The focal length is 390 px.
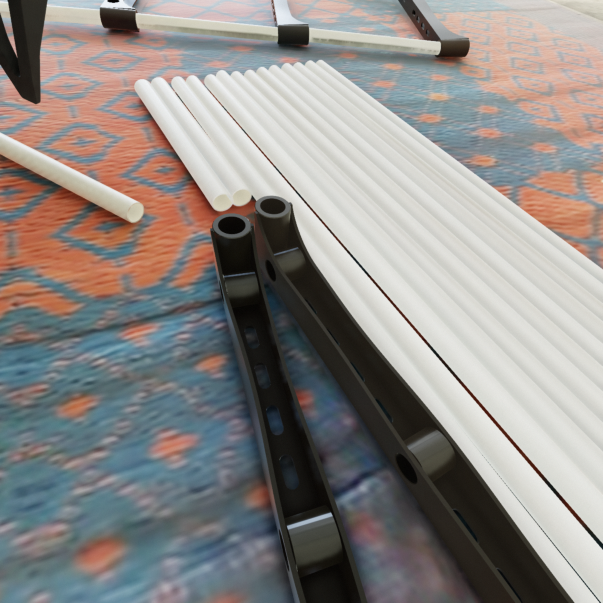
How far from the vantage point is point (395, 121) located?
1.125 ft

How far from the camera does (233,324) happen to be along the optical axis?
18.0 centimetres

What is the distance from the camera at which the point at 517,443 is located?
6.76 inches

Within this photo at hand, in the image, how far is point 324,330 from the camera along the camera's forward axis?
0.606 ft

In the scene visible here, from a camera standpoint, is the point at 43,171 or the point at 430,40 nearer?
the point at 43,171

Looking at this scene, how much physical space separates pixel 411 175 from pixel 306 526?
248 mm

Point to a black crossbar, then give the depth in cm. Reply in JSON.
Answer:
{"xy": [309, 569], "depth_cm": 12.7}

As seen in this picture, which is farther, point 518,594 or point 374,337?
point 374,337

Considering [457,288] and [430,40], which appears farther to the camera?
[430,40]

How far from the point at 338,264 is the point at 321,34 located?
0.370m

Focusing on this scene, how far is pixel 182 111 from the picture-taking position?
1.015 feet

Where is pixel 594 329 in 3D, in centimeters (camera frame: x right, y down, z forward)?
(15.9, 1.5, 21.2)

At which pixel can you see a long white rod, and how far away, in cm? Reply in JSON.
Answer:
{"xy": [578, 487], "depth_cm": 15.5}

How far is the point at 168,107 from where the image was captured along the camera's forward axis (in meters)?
0.319

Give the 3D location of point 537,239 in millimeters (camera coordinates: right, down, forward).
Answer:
(154, -40, 254)

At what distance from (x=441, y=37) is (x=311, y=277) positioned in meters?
0.443

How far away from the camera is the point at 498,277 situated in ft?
0.743

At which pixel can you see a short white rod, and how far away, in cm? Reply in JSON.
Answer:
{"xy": [47, 168], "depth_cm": 24.9}

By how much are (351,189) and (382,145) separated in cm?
7.0

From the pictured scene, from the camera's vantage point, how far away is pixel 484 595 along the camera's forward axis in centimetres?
13.6
